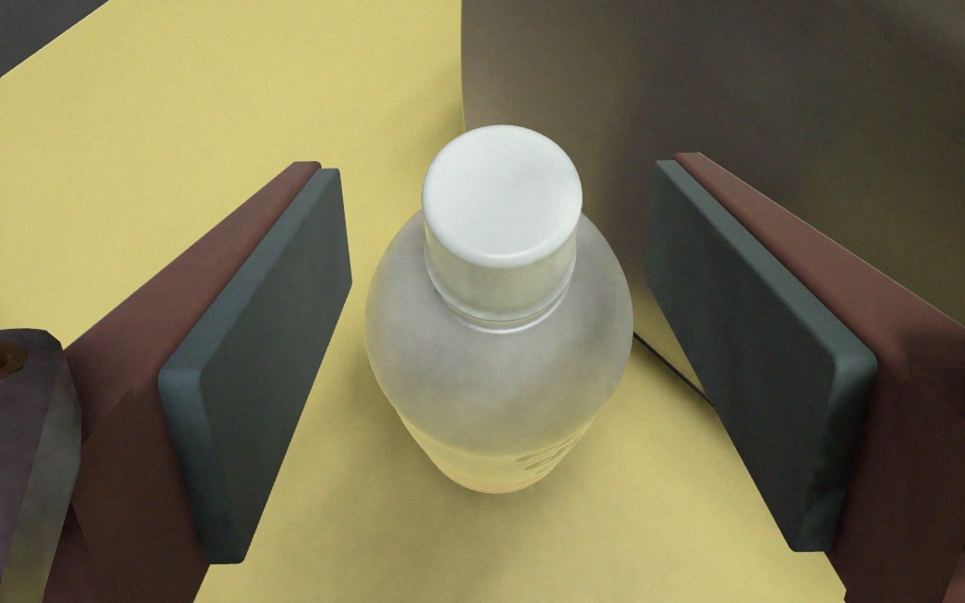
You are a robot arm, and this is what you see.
Q: How much lateral travel brings the tool tip in line with the spot at pixel <602, 178> in cm? No need to be exact.
A: 3 cm to the right.
Q: What translation of the gripper, in its own frame, lands the fingertips on the spot at pixel <384, 353> in cm? No need to be exact.
A: 2 cm to the left, then 4 cm down, then 3 cm forward.
Q: The spot at pixel <638, 482> closer than 44 cm to the fingertips? (yes/no)
A: Yes.
Q: With 5 cm more along my pointing direction, would I still be short of the spot at pixel <602, 178>? (yes/no)
A: Yes.
